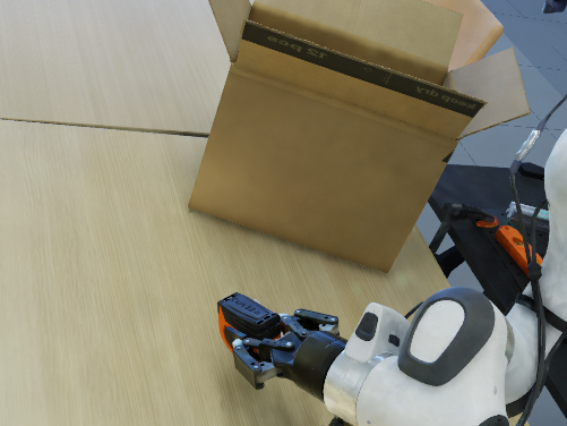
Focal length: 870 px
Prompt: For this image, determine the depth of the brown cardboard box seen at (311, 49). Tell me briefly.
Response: I'd say 1.12 m.

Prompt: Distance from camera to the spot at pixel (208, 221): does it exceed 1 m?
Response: yep

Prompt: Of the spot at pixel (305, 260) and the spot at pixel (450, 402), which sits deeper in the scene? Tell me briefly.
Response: The spot at pixel (305, 260) is farther.

